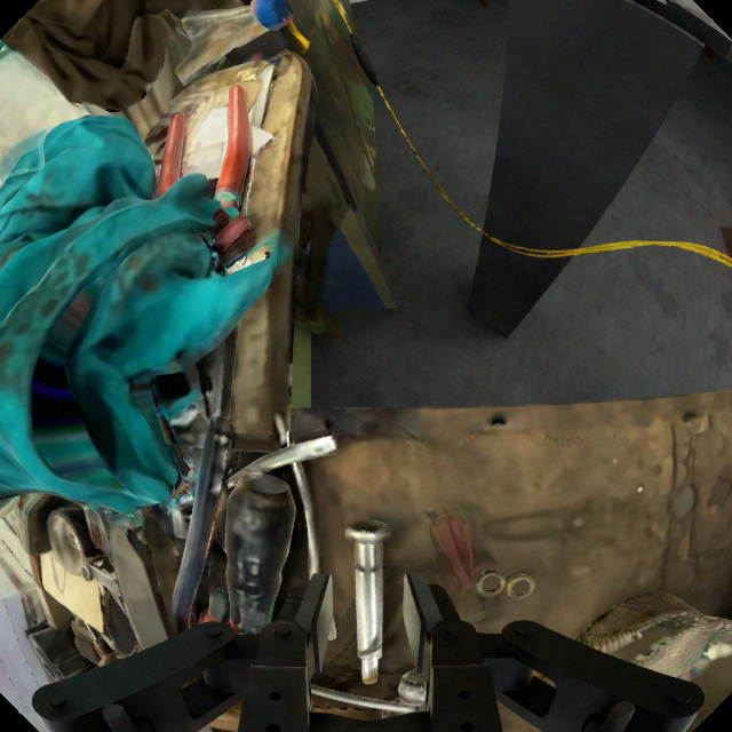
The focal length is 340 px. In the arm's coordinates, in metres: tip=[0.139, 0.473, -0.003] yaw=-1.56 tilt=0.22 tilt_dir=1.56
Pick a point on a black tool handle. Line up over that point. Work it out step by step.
Black tool handle: pixel (255, 559)
Going straight down, the gripper lands at: (378, 578)
Offset right in the image ≈ -0.045 m
Offset up in the image ≈ 0.012 m
Image right, in the arm's axes = (cos(yaw), sin(yaw)) = (cos(-1.56), sin(-1.56)) = (0.011, -1.000)
Image up, in the arm's axes = (-sin(yaw), cos(yaw)) = (1.000, 0.011)
Move = offset right · image right + offset up · image up = -0.045 · (0.011, -1.000) + 0.012 · (1.000, 0.011) = (0.012, 0.045) m
Goal = tip + move = (0.139, 0.473) + (0.012, 0.045) = (0.151, 0.518) m
Length of the move = √(0.012² + 0.045²) = 0.047 m
Lined up to begin with (within 0.02 m)? 0.047 ≥ 0.02, so no
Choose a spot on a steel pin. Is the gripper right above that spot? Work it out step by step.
Steel pin: pixel (372, 555)
Going straight down, the gripper lands at: (378, 578)
Offset right in the image ≈ -0.003 m
Offset up in the image ≈ 0.012 m
Image right, in the arm's axes = (cos(yaw), sin(yaw)) = (cos(-1.56), sin(-1.56)) = (0.011, -1.000)
Image up, in the arm's axes = (-sin(yaw), cos(yaw)) = (1.000, 0.011)
Move = offset right · image right + offset up · image up = -0.003 · (0.011, -1.000) + 0.012 · (1.000, 0.011) = (0.012, 0.003) m
Goal = tip + move = (0.139, 0.473) + (0.012, 0.003) = (0.151, 0.476) m
Length of the move = √(0.012² + 0.003²) = 0.012 m
Lined up (within 0.02 m)? 0.012 < 0.02, so yes
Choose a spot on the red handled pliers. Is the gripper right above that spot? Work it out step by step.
Red handled pliers: pixel (239, 159)
Going straight down, the gripper lands at: (378, 578)
Offset right in the image ≈ -0.066 m
Offset up in the image ≈ 0.197 m
Image right, in the arm's axes = (cos(yaw), sin(yaw)) = (cos(-1.56), sin(-1.56)) = (0.011, -1.000)
Image up, in the arm's axes = (-sin(yaw), cos(yaw)) = (1.000, 0.011)
Move = offset right · image right + offset up · image up = -0.066 · (0.011, -1.000) + 0.197 · (1.000, 0.011) = (0.196, 0.068) m
Goal = tip + move = (0.139, 0.473) + (0.196, 0.068) = (0.335, 0.541) m
Length of the move = √(0.196² + 0.068²) = 0.207 m
Lined up (within 0.02 m)? 0.207 ≥ 0.02, so no
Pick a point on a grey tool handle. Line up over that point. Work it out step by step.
Grey tool handle: pixel (215, 469)
Going straight down, the gripper lands at: (378, 578)
Offset right in the image ≈ -0.064 m
Offset up in the image ≈ 0.048 m
Image right, in the arm's axes = (cos(yaw), sin(yaw)) = (cos(-1.56), sin(-1.56)) = (0.011, -1.000)
Image up, in the arm's axes = (-sin(yaw), cos(yaw)) = (1.000, 0.011)
Move = offset right · image right + offset up · image up = -0.064 · (0.011, -1.000) + 0.048 · (1.000, 0.011) = (0.047, 0.065) m
Goal = tip + move = (0.139, 0.473) + (0.047, 0.065) = (0.186, 0.538) m
Length of the move = √(0.047² + 0.065²) = 0.080 m
Lined up to begin with (within 0.02 m)? 0.080 ≥ 0.02, so no
